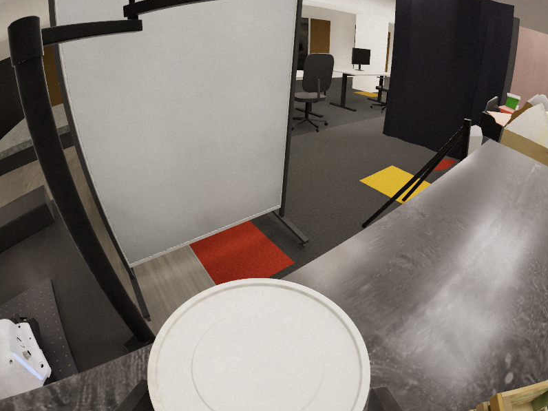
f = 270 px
(1) From where this photo was taken, how far away is the spot at (309, 337)? Round it.
Solution: 0.09 m from the camera.
(2) From where this photo was taken, how far away is the light wooden box at pixel (516, 403)? Round it.
Solution: 0.14 m from the camera.
(3) From where this photo was taken, how far away is the spot at (439, 341)? Round it.
Solution: 0.24 m from the camera.
(4) From where this photo was taken, how far away is the spot at (56, 330)? Round it.
Solution: 0.42 m from the camera.
(5) From where this photo was taken, how far away is the spot at (547, 321)? Round it.
Solution: 0.22 m from the camera.
(6) From where this photo was taken, how far away is the spot at (102, 306)? Round it.
Solution: 0.50 m from the camera.
